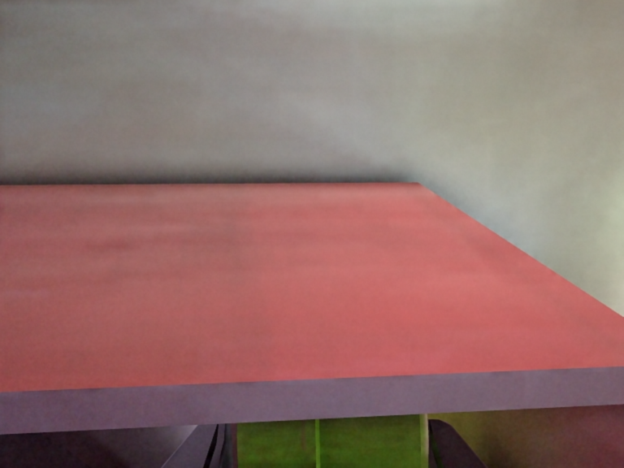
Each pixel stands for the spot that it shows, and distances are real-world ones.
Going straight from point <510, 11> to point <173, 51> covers 0.064 meters.
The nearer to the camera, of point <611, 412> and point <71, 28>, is point <611, 412>.
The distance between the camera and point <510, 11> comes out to 0.133 meters.
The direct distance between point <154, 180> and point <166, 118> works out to 0.012 meters.
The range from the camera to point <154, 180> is 0.133 meters.
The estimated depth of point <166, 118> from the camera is 0.131 meters.
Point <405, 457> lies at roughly 0.074 meters from the camera.
